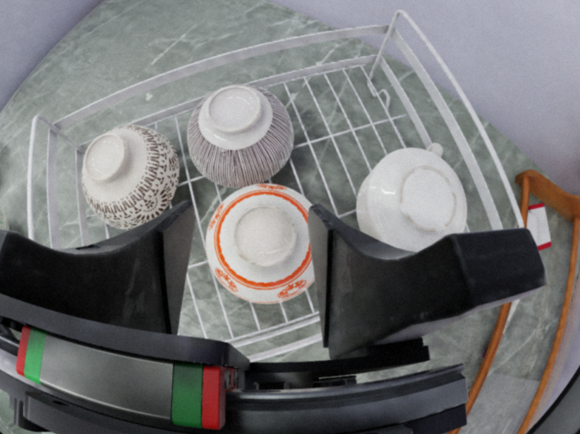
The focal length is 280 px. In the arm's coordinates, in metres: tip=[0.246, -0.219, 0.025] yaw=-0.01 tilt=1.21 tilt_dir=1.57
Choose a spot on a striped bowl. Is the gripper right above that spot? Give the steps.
Striped bowl: pixel (240, 147)
Where the gripper would land: (258, 223)
Error right in the image ≈ -0.018 m
Error up in the image ≈ 0.068 m
Image right, in the arm's axes = (cos(yaw), sin(yaw)) = (cos(-0.01), sin(-0.01)) = (1.000, -0.010)
Image up, in the arm's axes = (-sin(yaw), cos(yaw)) = (0.010, 1.000)
Move = error right × image right + error up × image up = -0.018 × (1.000, -0.010) + 0.068 × (0.010, 1.000) = (-0.017, 0.068) m
Goal = tip + move = (0.246, -0.219) + (-0.017, 0.068) = (0.229, -0.151) m
Length of the move = √((-0.017)² + 0.068²) = 0.070 m
Lined up (within 0.02 m)? 0.070 ≥ 0.02, so no
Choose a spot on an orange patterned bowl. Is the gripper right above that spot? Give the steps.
Orange patterned bowl: pixel (266, 236)
Where the gripper would land: (258, 223)
Error right in the image ≈ 0.006 m
Error up in the image ≈ -0.010 m
Image right, in the arm's axes = (cos(yaw), sin(yaw)) = (cos(-0.01), sin(-0.01)) = (1.000, -0.010)
Image up, in the arm's axes = (-sin(yaw), cos(yaw)) = (0.010, 1.000)
Move = error right × image right + error up × image up = 0.006 × (1.000, -0.010) + (-0.010) × (0.010, 1.000) = (0.006, -0.010) m
Goal = tip + move = (0.246, -0.219) + (0.006, -0.010) = (0.252, -0.229) m
Length of the move = √(0.006² + (-0.010)²) = 0.012 m
Lined up (within 0.02 m)? 0.012 < 0.02, so yes
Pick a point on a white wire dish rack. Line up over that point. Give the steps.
White wire dish rack: pixel (301, 41)
Where the gripper would land: (258, 223)
Error right in the image ≈ 0.039 m
Error up in the image ≈ 0.186 m
Image right, in the arm's axes = (cos(yaw), sin(yaw)) = (cos(-0.01), sin(-0.01)) = (1.000, -0.010)
Image up, in the arm's axes = (-sin(yaw), cos(yaw)) = (0.010, 1.000)
Move = error right × image right + error up × image up = 0.039 × (1.000, -0.010) + 0.186 × (0.010, 1.000) = (0.041, 0.186) m
Goal = tip + move = (0.246, -0.219) + (0.041, 0.186) = (0.287, -0.033) m
Length of the move = √(0.041² + 0.186²) = 0.190 m
Already lined up (within 0.02 m)? 0.190 ≥ 0.02, so no
